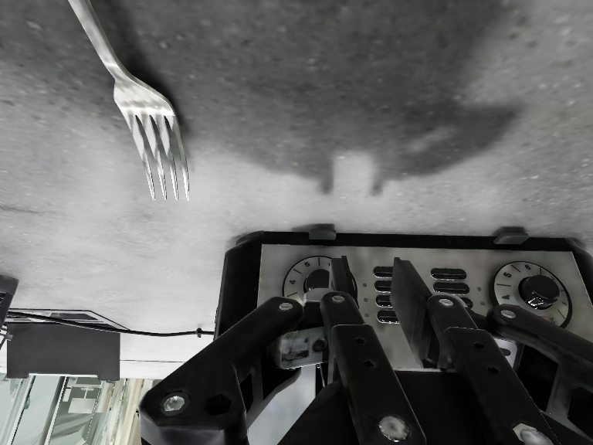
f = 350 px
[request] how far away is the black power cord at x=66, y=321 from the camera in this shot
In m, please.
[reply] 0.528
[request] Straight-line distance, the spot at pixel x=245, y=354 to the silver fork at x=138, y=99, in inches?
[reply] 4.7
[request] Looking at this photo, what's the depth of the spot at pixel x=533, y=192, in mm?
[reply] 214
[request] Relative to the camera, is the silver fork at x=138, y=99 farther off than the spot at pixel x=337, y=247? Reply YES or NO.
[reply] NO
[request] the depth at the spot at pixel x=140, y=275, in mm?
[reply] 366
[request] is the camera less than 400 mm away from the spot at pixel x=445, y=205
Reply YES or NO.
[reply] YES
